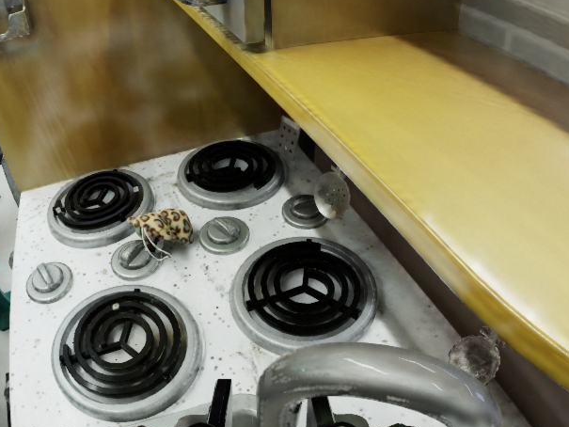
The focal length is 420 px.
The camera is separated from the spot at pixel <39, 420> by 273 mm.
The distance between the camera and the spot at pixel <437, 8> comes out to 206 mm.
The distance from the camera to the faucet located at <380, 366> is 122 mm.
